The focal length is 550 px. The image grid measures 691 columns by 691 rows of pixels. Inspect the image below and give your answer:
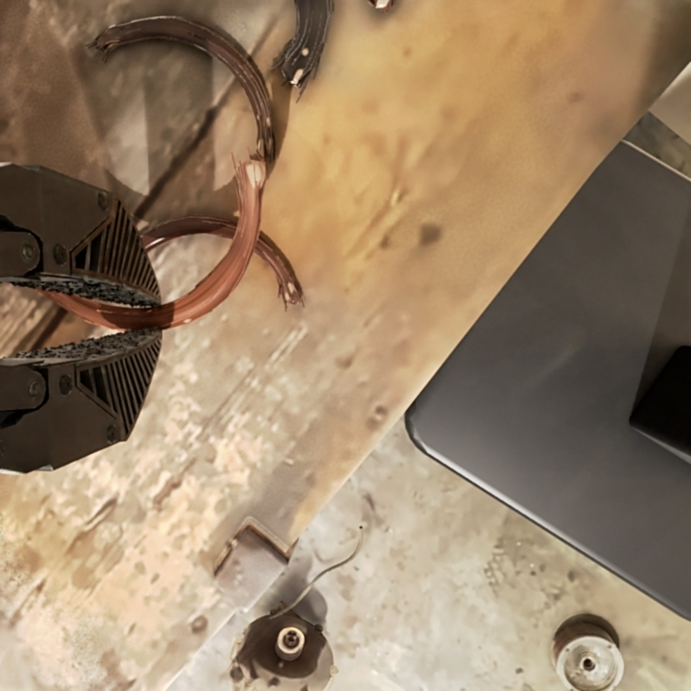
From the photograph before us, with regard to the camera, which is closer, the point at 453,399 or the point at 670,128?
the point at 453,399

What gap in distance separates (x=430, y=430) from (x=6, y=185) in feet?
2.690

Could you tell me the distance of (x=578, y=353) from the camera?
859 millimetres

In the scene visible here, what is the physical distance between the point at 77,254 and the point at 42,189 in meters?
0.021

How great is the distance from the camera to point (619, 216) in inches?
33.08

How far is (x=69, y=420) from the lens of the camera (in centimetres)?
13.3

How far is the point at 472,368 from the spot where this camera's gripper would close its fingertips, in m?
0.730

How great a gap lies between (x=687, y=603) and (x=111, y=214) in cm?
103.4

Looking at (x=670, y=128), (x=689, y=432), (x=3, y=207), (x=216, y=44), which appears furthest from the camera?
(x=670, y=128)

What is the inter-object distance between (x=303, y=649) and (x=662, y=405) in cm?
81.1

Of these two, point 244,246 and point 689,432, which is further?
point 689,432

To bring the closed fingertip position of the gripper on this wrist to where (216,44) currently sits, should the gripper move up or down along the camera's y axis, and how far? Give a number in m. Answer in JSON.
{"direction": "up", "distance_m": 0.113}

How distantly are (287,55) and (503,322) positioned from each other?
2.302 feet

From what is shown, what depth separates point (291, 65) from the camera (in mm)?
223

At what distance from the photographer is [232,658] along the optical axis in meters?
1.090

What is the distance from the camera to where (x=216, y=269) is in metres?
0.192

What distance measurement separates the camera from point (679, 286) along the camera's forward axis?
2.752 feet

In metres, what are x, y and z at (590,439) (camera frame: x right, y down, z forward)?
(0.383, 0.147, 0.866)

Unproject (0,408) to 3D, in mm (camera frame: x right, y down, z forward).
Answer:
(-69, 13, 110)

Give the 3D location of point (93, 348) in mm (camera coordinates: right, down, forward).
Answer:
(-75, 1, 164)

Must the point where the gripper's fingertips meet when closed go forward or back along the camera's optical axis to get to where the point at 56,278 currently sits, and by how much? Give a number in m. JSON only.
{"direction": "back", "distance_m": 0.068}

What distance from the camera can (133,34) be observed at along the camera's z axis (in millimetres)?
231

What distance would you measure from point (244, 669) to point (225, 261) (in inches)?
42.36

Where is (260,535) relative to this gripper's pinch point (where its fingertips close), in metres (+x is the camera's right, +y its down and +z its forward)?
(0.036, 0.093, 0.041)

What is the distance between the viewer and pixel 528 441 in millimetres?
875

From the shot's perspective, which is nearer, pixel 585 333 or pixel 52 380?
pixel 52 380

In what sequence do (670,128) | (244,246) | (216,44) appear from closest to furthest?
1. (244,246)
2. (216,44)
3. (670,128)
